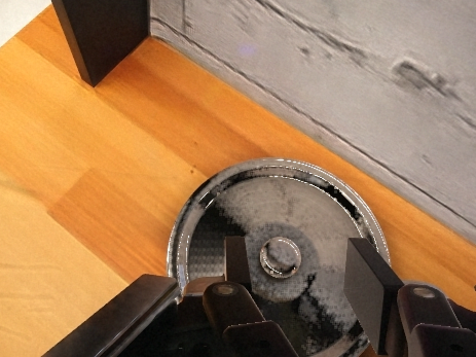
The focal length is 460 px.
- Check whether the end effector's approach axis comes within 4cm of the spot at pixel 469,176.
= No.
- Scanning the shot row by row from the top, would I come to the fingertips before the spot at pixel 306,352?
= Yes.
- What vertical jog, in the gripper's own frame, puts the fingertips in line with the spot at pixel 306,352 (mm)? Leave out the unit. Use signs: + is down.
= +47
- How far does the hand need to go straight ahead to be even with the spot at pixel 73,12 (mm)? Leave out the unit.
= 48
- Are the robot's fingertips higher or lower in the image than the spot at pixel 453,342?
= Higher.
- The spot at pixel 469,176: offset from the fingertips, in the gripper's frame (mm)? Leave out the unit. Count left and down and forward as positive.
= -70, -26, +19
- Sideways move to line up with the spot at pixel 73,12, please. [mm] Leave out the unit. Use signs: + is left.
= +88
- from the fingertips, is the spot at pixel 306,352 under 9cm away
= Yes.
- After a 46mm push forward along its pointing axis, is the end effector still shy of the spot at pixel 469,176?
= No.
